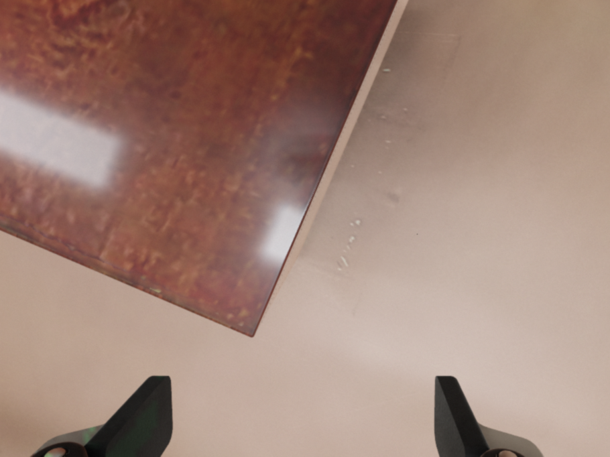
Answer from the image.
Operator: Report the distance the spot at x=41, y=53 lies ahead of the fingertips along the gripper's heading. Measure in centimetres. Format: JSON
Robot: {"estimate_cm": 9.2}
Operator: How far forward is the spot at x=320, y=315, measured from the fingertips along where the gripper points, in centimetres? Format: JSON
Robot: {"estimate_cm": 30.2}
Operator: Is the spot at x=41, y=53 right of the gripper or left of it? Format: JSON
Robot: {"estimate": "left"}
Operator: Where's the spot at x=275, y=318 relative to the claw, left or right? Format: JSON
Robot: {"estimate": "left"}
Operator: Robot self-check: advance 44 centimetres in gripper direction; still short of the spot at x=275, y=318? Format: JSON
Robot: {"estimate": false}
